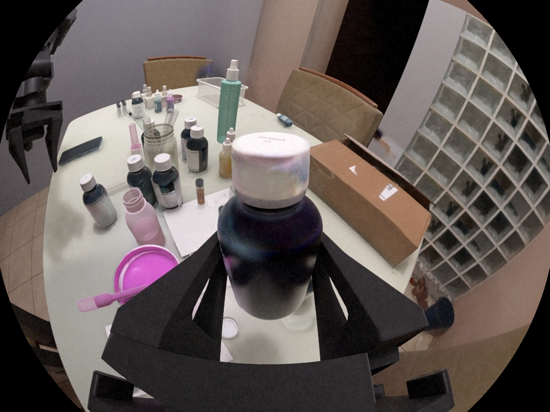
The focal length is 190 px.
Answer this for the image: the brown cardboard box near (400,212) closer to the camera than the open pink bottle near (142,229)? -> nope
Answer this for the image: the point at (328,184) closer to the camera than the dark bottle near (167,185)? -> nope
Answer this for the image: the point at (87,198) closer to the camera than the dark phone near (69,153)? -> yep
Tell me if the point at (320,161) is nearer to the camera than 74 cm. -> yep
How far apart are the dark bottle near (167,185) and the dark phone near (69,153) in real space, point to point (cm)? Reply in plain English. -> The distance of the dark bottle near (167,185) from the dark phone near (69,153) is about 47.8 cm.
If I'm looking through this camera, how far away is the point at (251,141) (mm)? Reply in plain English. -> The distance from the camera to the point at (251,141) is 64 mm.
